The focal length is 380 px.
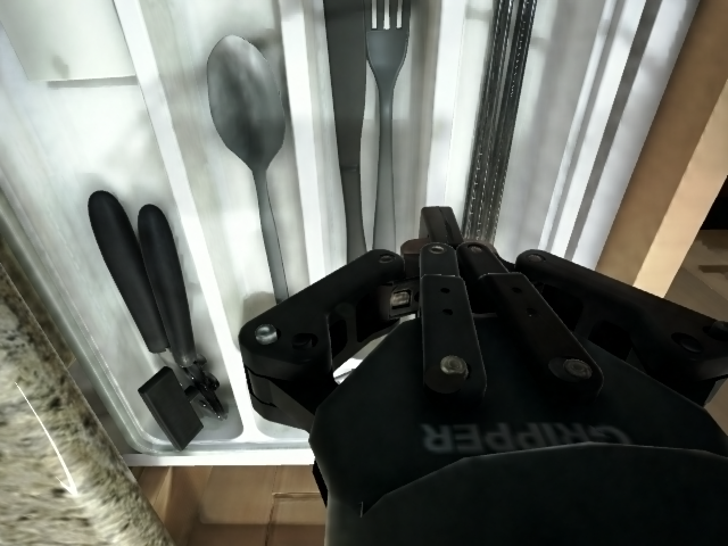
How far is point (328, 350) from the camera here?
89 mm

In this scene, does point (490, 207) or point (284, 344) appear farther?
point (490, 207)

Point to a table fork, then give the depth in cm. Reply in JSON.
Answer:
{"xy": [390, 47], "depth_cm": 18.9}

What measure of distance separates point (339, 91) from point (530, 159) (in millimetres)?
114

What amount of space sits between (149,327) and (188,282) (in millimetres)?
40

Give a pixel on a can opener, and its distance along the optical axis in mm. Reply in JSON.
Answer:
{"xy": [163, 331], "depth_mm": 271}

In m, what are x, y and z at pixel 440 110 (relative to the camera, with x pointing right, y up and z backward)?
(0.035, 0.075, -0.175)

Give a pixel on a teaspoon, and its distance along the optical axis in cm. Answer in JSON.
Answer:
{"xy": [255, 116], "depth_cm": 20.5}

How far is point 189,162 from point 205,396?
194 millimetres

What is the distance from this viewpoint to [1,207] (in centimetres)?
19.3

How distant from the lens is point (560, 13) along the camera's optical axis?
0.181m

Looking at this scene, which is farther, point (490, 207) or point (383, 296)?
point (490, 207)

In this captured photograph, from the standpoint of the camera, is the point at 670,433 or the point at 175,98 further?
the point at 175,98

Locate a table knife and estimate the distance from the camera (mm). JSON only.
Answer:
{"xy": [345, 13], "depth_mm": 180}

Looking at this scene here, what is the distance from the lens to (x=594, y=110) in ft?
0.560

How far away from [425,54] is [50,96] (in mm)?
196

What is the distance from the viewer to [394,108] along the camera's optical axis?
206 mm

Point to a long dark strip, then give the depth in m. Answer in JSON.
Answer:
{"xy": [487, 146], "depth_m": 0.212}

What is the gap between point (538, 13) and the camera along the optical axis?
0.183m

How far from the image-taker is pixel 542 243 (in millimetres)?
214

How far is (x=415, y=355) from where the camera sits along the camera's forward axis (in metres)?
0.089

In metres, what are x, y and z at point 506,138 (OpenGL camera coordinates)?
(0.079, 0.075, -0.211)
